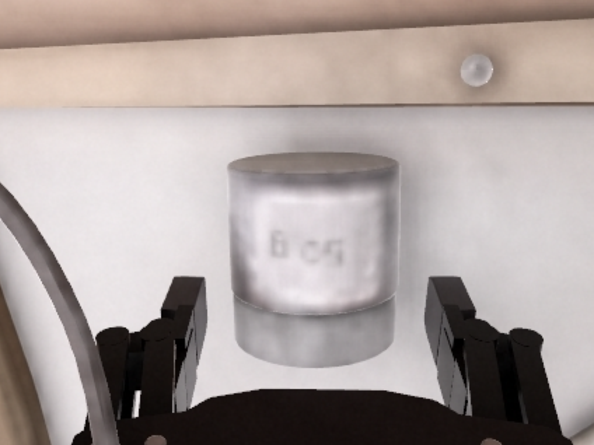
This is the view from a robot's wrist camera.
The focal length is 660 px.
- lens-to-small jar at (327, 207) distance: 7in
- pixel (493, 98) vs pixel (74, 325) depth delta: 3in
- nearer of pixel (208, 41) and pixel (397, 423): Pixel (397, 423)
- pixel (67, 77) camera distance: 9in
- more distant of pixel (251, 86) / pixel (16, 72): Pixel (16, 72)
